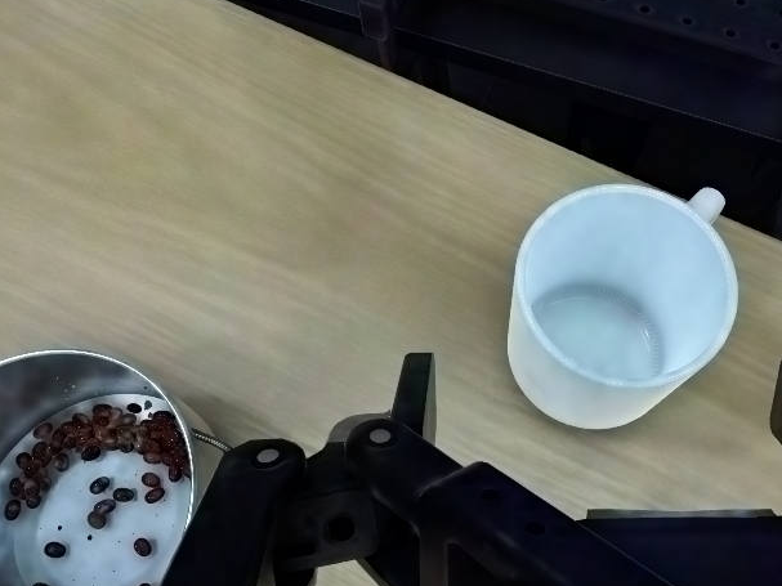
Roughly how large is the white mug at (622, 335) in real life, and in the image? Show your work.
Real span ≈ 9.6 cm
Opposite edges: (622, 184), (622, 425)
Apparent span = 425 - 184 = 241 px
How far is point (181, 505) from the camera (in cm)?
28.0
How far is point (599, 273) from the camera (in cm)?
30.1
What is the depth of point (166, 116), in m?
0.354
